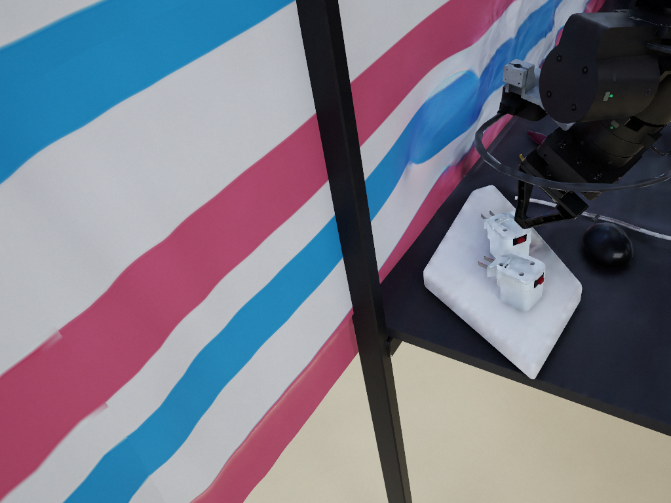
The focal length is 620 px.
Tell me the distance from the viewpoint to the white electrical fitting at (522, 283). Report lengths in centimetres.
67.8 centimeters
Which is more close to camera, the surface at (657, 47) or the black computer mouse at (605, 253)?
the surface at (657, 47)
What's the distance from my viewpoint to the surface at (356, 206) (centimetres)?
62.0 centimeters
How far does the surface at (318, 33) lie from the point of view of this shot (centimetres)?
51.2 centimeters
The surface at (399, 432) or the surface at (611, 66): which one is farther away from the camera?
the surface at (399, 432)
